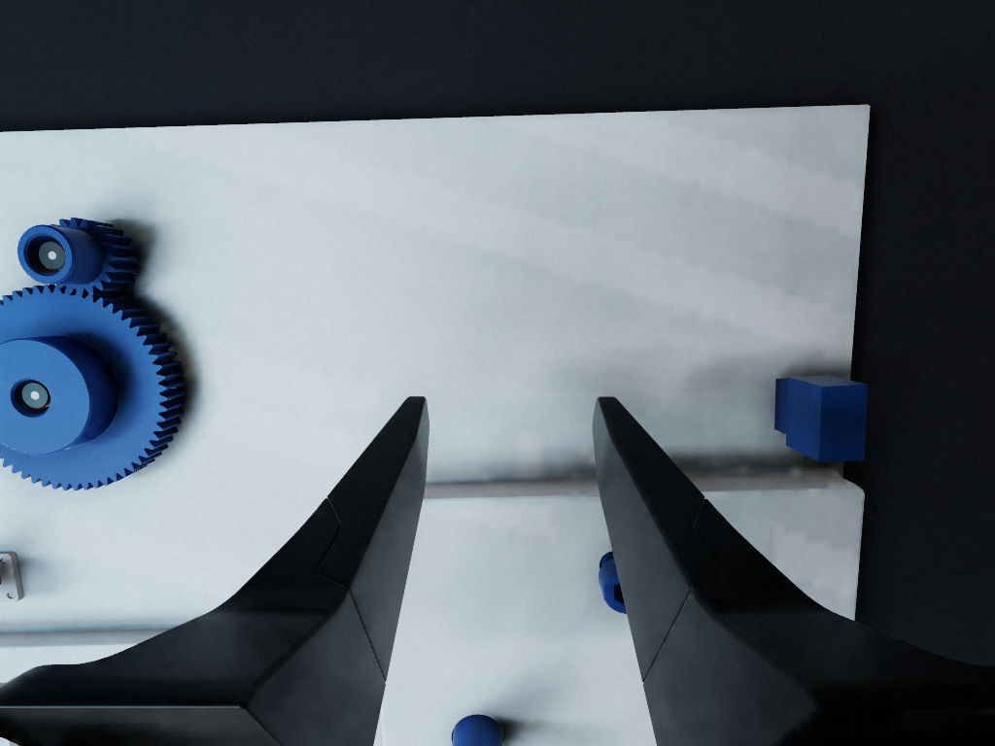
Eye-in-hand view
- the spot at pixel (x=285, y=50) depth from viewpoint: 0.153 metres
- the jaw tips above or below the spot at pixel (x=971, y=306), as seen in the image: below
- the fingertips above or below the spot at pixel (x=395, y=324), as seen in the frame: below
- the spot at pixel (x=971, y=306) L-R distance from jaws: 0.149 metres right
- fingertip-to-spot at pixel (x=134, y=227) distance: 0.130 metres
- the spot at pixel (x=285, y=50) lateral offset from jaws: 0.067 metres left
